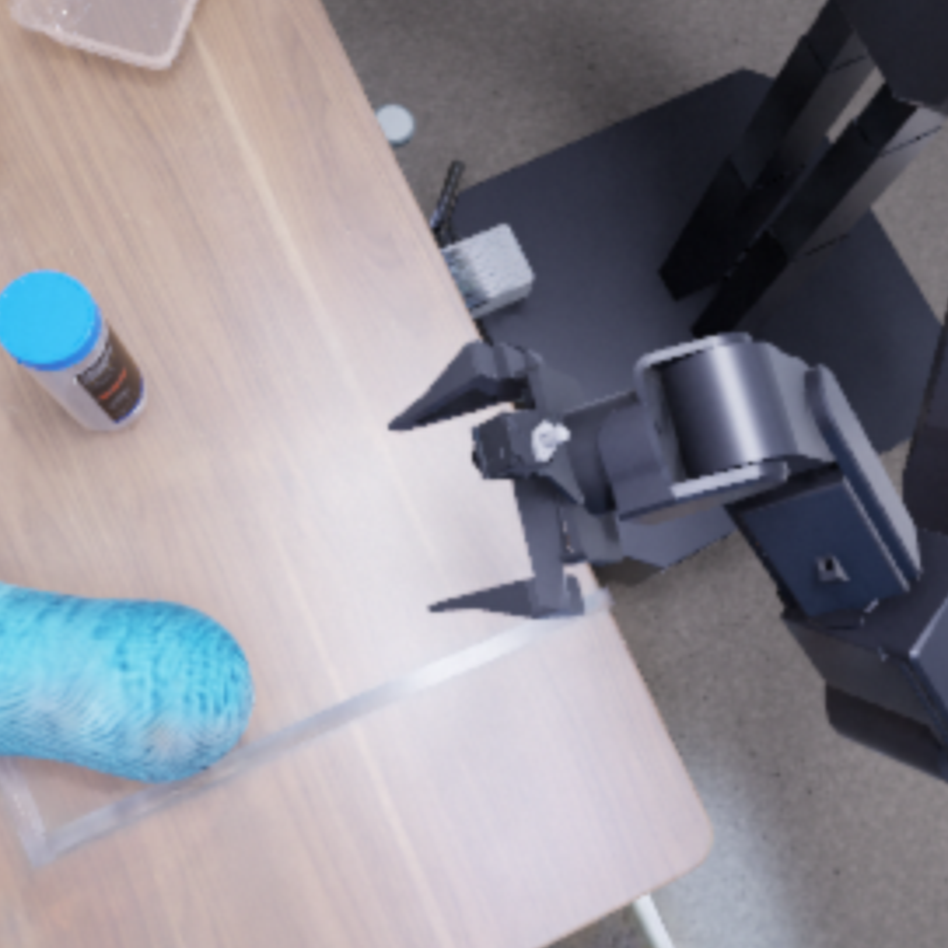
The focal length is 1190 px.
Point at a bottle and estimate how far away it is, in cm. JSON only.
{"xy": [103, 386], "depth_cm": 83.5}
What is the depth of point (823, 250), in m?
1.358
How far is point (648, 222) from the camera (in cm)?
170.7
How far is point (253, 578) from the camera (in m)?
0.922
